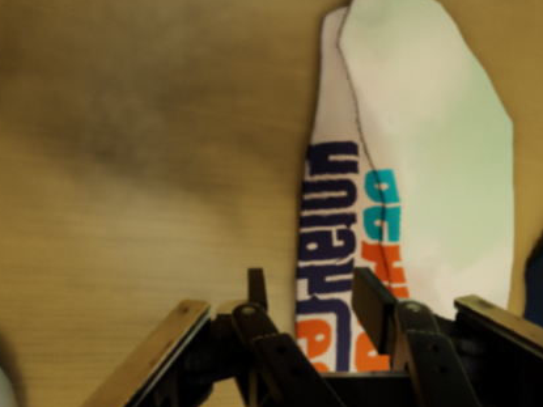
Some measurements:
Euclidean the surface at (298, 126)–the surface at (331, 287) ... 11 centimetres
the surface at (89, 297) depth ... 20 centimetres
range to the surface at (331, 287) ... 24 centimetres
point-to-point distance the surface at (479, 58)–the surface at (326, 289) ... 18 centimetres
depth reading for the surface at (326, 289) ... 24 centimetres
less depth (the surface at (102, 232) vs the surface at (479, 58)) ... the surface at (102, 232)
